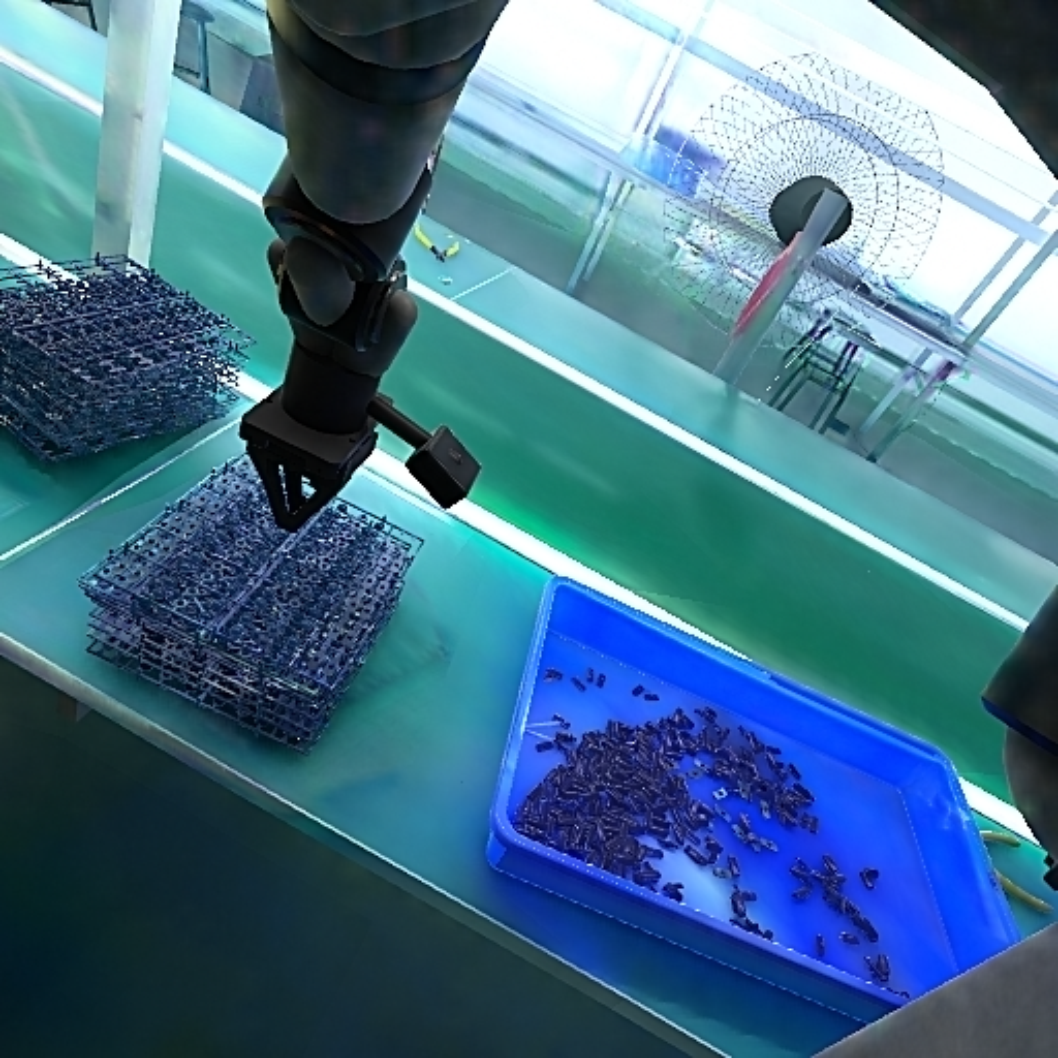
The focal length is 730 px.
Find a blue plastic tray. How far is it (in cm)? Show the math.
Pixel: (957, 904)
Opposite edges: (513, 715), (1016, 924)
Size in pixels = sqrt((1016 - 513)**2 + (924 - 715)**2) = 545 px
True size ~ 45.6 cm
Depth = focal length * true size / size in pixels = 730 * 45.6 / 545 = 61.1 cm
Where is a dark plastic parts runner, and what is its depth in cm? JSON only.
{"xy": [232, 587], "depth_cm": 51.2}
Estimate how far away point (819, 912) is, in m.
0.61
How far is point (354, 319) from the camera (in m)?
0.38
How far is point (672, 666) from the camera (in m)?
0.74
